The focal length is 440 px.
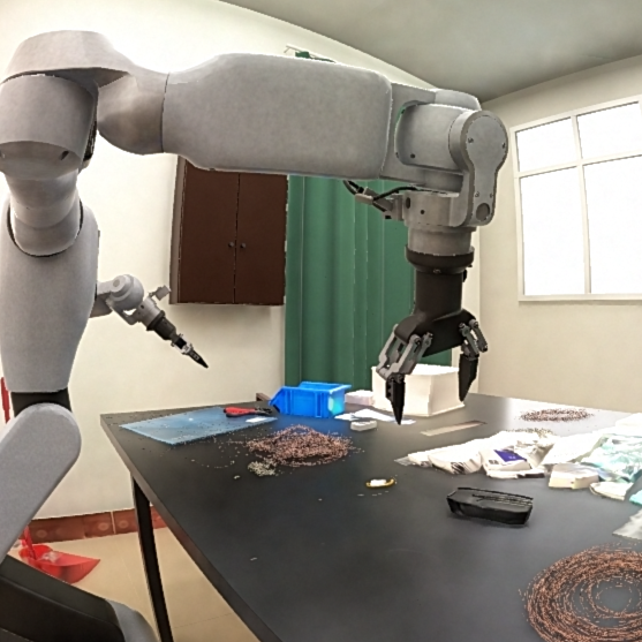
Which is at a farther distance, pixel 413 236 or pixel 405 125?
pixel 413 236

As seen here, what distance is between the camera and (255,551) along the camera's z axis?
0.432m

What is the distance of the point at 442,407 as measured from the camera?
118.0 cm

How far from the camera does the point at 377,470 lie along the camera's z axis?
0.709m

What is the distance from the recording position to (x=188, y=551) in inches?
18.29

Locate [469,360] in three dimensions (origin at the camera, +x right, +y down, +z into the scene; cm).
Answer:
(16.8, 4.4, 47.9)

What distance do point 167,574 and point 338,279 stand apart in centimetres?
172.8

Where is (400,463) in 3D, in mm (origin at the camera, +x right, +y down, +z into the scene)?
(139, 252, 744)

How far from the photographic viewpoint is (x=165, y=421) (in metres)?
1.033

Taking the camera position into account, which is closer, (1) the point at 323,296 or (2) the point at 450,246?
(2) the point at 450,246

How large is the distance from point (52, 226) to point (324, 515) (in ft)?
1.725

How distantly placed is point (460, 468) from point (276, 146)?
1.894 ft

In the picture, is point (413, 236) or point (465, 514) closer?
point (413, 236)

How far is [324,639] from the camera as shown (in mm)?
284

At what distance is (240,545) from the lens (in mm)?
443

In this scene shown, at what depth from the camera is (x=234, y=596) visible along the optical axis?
35.4cm

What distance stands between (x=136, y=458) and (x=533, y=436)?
0.768 meters
